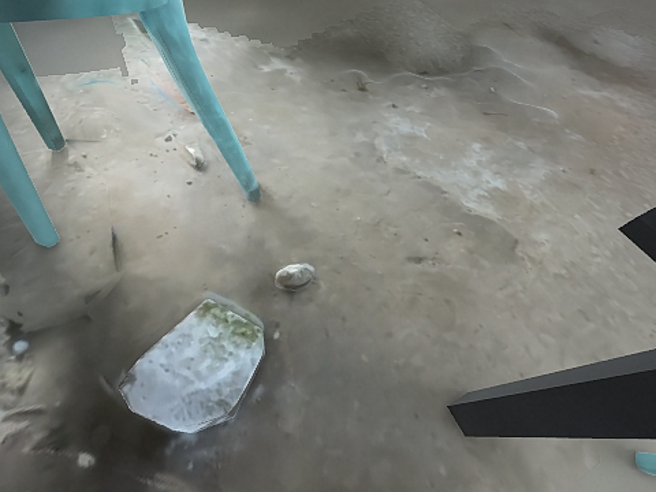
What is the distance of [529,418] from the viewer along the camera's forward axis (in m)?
0.323

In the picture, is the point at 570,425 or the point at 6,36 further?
the point at 6,36

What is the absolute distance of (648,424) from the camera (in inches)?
8.68

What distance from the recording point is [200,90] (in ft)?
1.680

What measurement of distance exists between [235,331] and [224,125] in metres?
0.374

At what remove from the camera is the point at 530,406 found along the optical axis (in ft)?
1.035

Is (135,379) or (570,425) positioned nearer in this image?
(570,425)

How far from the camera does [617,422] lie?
0.241 meters

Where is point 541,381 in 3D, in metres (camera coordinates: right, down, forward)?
(0.220, 0.141, 0.319)

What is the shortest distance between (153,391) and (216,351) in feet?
0.294

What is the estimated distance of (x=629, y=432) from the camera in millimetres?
234

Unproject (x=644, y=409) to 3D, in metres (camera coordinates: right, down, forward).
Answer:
(0.223, 0.116, 0.219)

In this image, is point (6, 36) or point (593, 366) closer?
point (593, 366)

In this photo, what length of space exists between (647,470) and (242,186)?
810 millimetres

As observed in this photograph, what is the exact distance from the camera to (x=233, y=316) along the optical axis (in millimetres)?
493

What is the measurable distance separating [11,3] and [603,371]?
675 mm

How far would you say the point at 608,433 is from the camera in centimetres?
25.0
